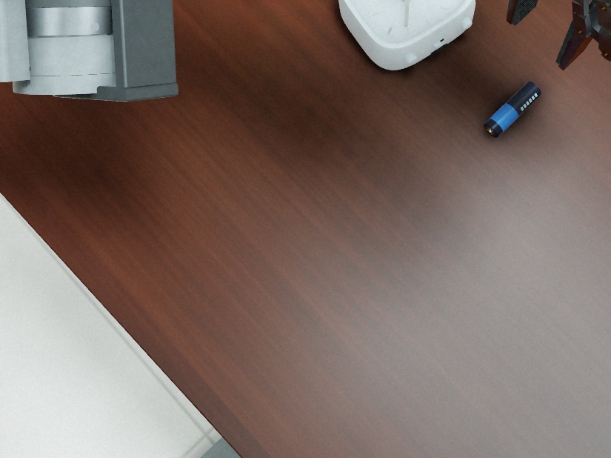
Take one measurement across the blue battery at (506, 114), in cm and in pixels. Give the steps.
True size ≈ 5.1 cm
Endpoints: (488, 133), (536, 85)
Apparent size = √((536 - 488)² + (133 - 85)²) = 68 px
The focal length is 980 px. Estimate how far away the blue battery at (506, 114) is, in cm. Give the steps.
Distance from the camera = focal length · true size / apparent size = 980 · 5.1 / 68 = 73.5 cm
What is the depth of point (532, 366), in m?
0.670
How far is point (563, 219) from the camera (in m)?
0.705
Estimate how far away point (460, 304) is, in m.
0.685
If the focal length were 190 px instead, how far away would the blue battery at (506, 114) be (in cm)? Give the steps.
Distance from the camera = focal length · true size / apparent size = 190 · 5.1 / 68 = 14.2 cm
